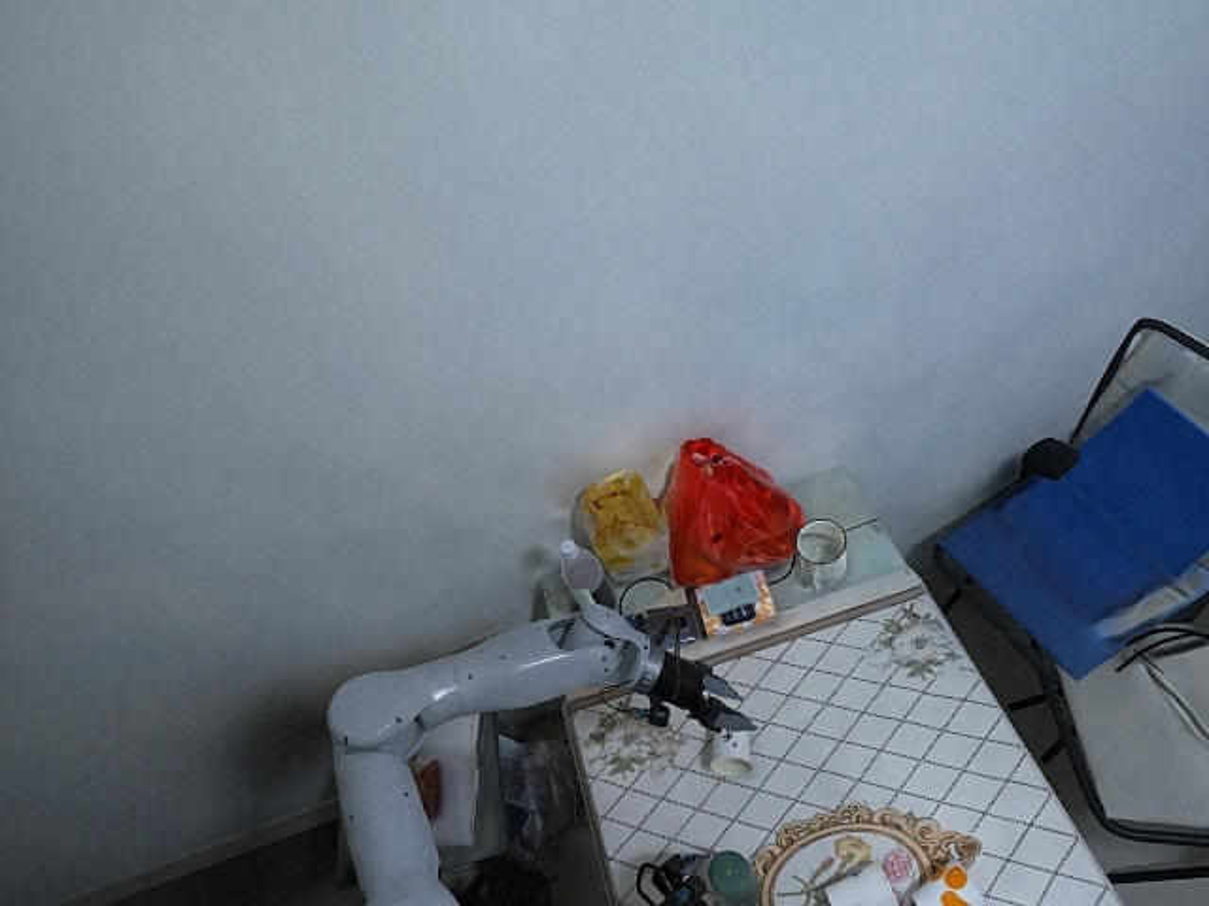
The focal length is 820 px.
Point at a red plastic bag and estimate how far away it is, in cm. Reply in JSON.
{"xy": [764, 523], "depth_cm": 153.3}
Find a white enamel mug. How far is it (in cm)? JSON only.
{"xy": [826, 555], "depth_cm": 161.3}
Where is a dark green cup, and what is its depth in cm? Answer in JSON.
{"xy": [730, 869], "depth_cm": 122.2}
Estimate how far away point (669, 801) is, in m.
1.41
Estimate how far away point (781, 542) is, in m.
1.59
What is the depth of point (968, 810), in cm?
128.0
